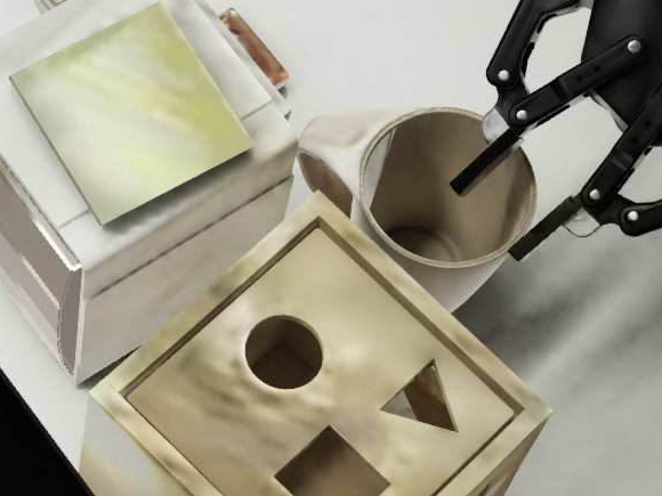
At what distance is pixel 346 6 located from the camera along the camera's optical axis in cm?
134.6

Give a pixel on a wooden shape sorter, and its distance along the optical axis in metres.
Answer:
(319, 276), 1.131 metres

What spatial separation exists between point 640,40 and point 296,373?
23.7 cm

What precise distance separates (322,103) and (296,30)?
0.043 m

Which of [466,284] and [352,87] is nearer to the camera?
[466,284]

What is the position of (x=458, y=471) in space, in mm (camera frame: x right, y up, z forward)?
(54, -94, 1107)

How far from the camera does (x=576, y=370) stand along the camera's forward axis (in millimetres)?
1281

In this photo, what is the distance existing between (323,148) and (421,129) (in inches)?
1.89

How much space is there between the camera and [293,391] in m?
1.107

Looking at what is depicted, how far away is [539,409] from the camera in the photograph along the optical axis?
3.653 feet

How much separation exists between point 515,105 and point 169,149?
6.14 inches

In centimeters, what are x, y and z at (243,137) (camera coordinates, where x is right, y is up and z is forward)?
(-3.8, 4.8, 113.4)

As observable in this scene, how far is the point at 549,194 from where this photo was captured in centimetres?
131.9

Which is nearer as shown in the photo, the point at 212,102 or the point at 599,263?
the point at 212,102

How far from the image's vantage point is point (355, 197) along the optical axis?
3.903 ft

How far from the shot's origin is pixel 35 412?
1.231m

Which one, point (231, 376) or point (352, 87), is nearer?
point (231, 376)

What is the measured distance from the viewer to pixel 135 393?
43.09 inches
